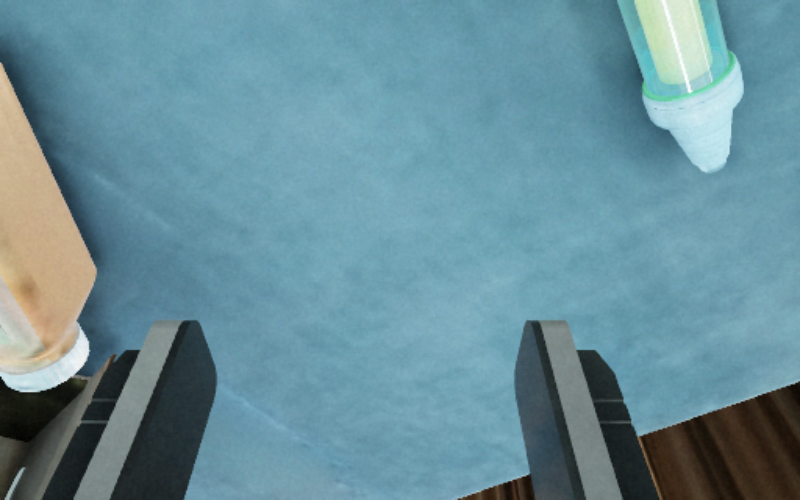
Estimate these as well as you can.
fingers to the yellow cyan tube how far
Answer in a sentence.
The distance separating the yellow cyan tube from the fingertips is 15.5 centimetres.

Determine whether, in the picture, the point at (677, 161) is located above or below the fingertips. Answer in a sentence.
In the picture, the point at (677, 161) is above the fingertips.

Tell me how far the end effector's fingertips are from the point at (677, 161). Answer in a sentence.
Measured at the fingertips, my distance to the point at (677, 161) is 19.6 centimetres.

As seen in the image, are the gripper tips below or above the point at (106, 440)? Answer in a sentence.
The gripper tips appear above the point at (106, 440) in the image.

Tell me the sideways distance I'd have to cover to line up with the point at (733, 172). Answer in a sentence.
Measured left/right from the fingertips, the point at (733, 172) sits 15.6 centimetres to the right.

